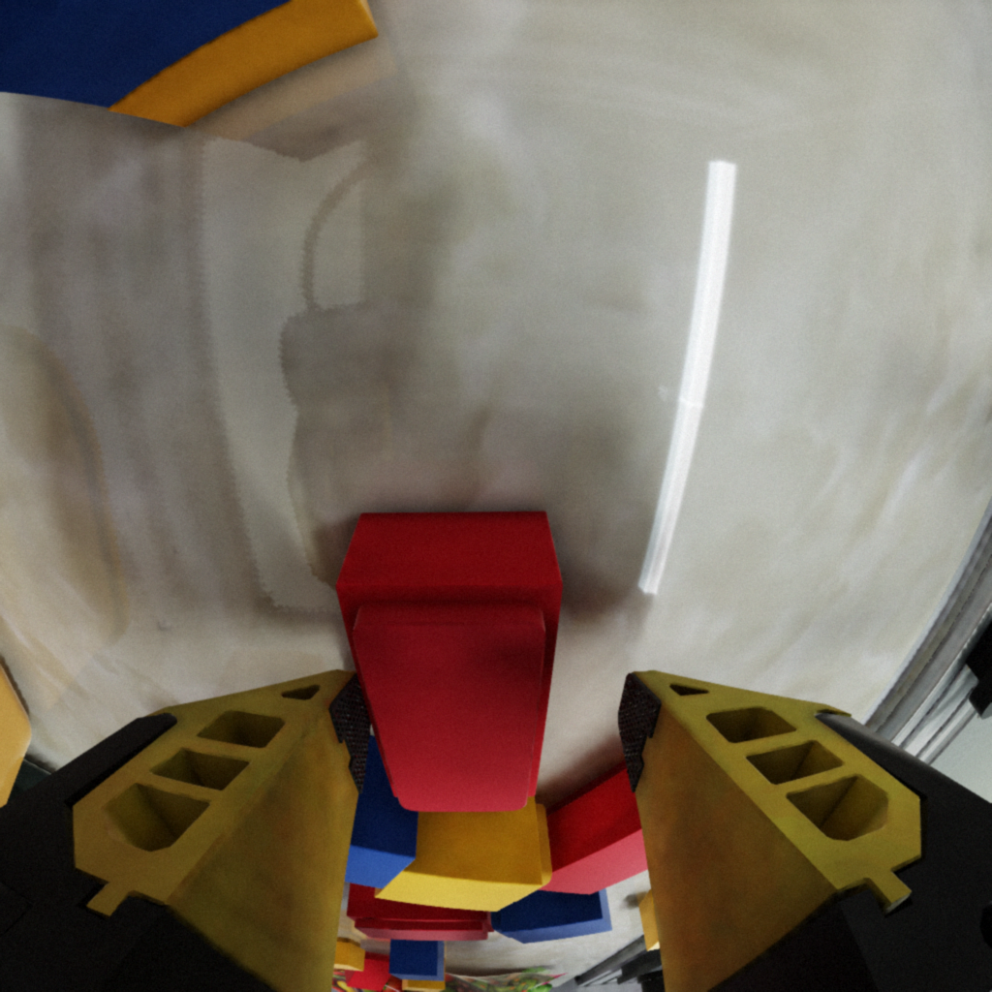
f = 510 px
To grasp the spot at pixel x=894, y=231, the jaws have to slide right.
The alignment correction needed for the spot at pixel x=475, y=376 in the gripper frame is 0.3 centimeters to the left and 5.7 centimeters up.
The lateral move that lines the hand up with the spot at pixel x=101, y=624 is 10.0 centimeters to the left.
The gripper's remaining advance to be level with the spot at pixel x=894, y=231 is 0.6 centimeters.
The forward offset of the spot at pixel x=475, y=376 from the gripper's fingertips along the gripper's pointing direction is 0.8 centimeters.
Going by the hand-eye camera, the hand must shift toward the spot at pixel x=894, y=231 up.
Along the tool axis, the spot at pixel x=101, y=624 sits beyond the tool tip by 1.2 centimeters.
